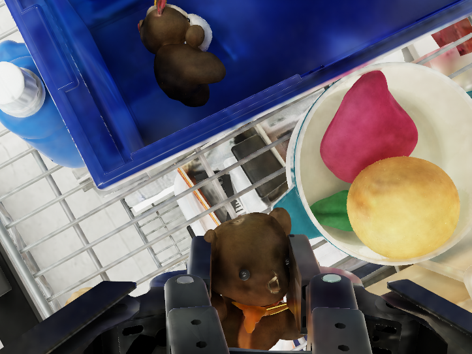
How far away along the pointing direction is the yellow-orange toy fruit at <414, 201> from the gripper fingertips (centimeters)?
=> 9.3 cm.
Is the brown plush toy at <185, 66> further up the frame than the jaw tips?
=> Yep.
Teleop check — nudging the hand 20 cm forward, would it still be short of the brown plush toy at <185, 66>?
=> Nope.
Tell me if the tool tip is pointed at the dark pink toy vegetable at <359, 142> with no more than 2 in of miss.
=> Nope.
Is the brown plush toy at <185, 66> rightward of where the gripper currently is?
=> Nope.
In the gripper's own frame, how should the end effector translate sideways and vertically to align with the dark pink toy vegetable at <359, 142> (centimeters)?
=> Right by 7.6 cm; up by 2.2 cm.
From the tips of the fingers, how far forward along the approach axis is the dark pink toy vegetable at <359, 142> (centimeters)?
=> 13.1 cm.
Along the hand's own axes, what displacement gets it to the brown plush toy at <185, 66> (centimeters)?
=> Left by 3.3 cm; up by 6.7 cm; forward by 14.0 cm.
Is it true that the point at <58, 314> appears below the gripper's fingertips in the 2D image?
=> Yep.
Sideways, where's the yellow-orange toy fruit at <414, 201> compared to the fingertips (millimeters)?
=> Right by 99 mm.
